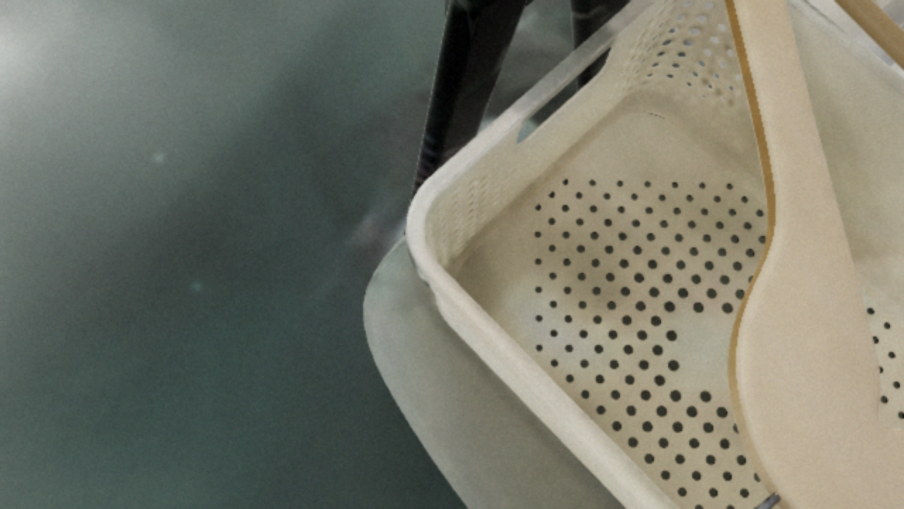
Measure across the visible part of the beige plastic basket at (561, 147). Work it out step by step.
True span ~ 23.5 cm
Opposite edges: (584, 42), (588, 469)
Apparent span = sqrt((588 - 584)**2 + (469 - 42)**2) = 427 px
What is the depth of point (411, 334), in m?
0.46
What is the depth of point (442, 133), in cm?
40.8
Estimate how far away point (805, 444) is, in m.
0.20
